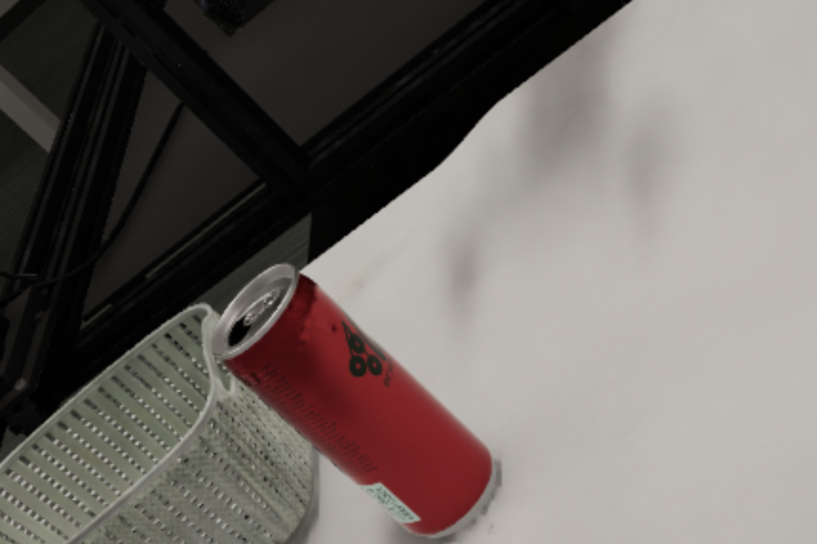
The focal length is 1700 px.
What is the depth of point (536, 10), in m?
1.224
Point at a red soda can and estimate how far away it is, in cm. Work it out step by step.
Pixel: (331, 350)
Opposite edges: (237, 296), (478, 511)
Apparent size = √((478 - 237)² + (511 - 296)²) = 323 px
True size ≈ 15.3 cm
Distance = focal length · true size / apparent size = 1700 · 15.3 / 323 = 80.5 cm
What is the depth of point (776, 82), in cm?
87.7
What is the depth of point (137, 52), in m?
1.232
